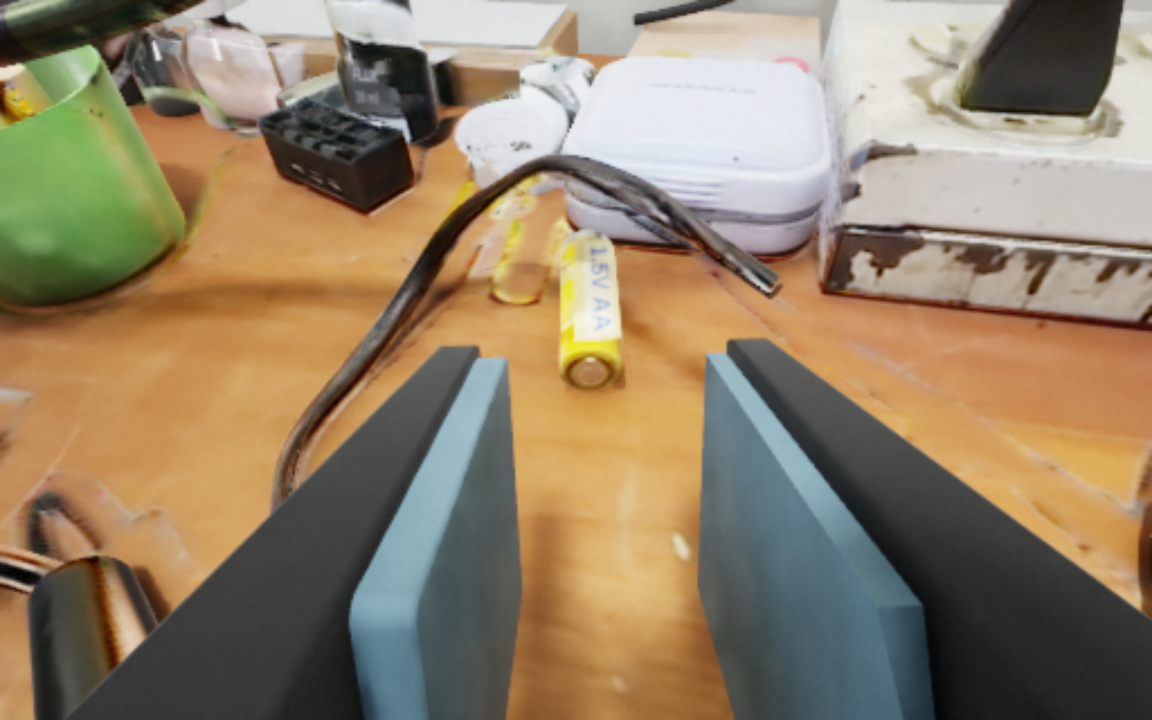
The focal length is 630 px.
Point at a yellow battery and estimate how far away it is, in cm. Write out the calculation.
Position in the image: (597, 361)
Opposite edges: (560, 310), (618, 310)
Size in the image = 618 - 560 = 58 px
Actual size: about 1.3 cm
Depth = focal length * actual size / size in the image = 630 * 1.3 / 58 = 14.1 cm
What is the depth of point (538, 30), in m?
0.25
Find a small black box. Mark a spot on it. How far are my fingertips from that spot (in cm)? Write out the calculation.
Where the fingertips would meet: pixel (605, 478), depth: about 6.8 cm
Small black box: pixel (367, 169), depth: about 18.6 cm
Forward = object depth - fingertip depth = 18.6 - 6.8 = 11.8 cm
Right of the fingertips: about -6.5 cm
Down from the fingertips: about -6.9 cm
Straight-line distance = sqrt(forward^2 + right^2 + down^2) = sqrt(11.8^2 + (-6.5)^2 + (-6.9)^2) = 15.1 cm
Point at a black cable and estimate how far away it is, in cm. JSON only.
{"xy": [466, 217], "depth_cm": 14.7}
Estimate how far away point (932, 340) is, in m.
0.15
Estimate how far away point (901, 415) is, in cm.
13.4
